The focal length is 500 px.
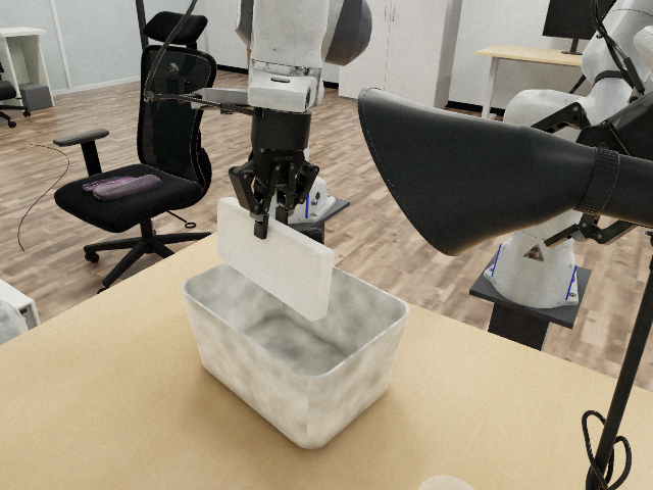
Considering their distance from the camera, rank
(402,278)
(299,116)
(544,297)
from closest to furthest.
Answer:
(299,116) < (544,297) < (402,278)

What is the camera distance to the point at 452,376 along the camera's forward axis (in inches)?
32.36

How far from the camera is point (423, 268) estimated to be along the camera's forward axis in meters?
2.59

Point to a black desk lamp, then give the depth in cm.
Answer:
[448, 177], 33.9 cm

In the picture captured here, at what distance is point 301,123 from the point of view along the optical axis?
2.007 ft

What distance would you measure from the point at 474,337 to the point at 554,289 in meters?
0.19

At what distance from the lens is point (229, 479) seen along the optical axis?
2.113 feet

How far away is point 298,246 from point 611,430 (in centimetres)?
38.2

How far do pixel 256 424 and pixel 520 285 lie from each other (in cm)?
56.9

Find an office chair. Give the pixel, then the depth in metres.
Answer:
(179, 169), 2.480 metres

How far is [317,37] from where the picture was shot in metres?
0.58

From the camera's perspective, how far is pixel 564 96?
852 mm

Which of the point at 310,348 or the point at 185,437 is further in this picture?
the point at 310,348

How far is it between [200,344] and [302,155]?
0.34 m

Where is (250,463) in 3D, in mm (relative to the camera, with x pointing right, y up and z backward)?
(-101, -292, -665)

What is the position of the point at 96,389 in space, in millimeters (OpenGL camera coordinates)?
(-357, -224, -773)

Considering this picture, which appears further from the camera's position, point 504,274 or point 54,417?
point 504,274

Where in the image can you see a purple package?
(109, 191)

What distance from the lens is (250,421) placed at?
72.8 cm

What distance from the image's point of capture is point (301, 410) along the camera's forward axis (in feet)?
2.10
